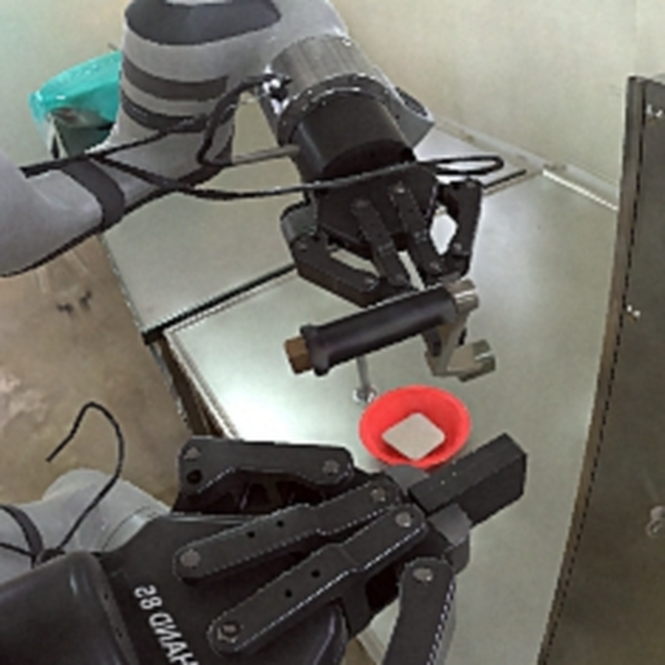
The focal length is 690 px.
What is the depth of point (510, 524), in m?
0.966
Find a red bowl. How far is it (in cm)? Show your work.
Pixel: (457, 420)
Edge pixels: (360, 427), (469, 427)
Size in pixels = 469 − 360 = 109 px
Real size ≈ 17.3 cm
Distance = focal length × real size / size in pixels = 690 × 17.3 / 109 = 109.5 cm
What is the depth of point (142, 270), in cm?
169.8
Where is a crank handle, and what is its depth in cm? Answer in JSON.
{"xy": [397, 321], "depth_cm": 30.4}
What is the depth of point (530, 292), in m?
1.389
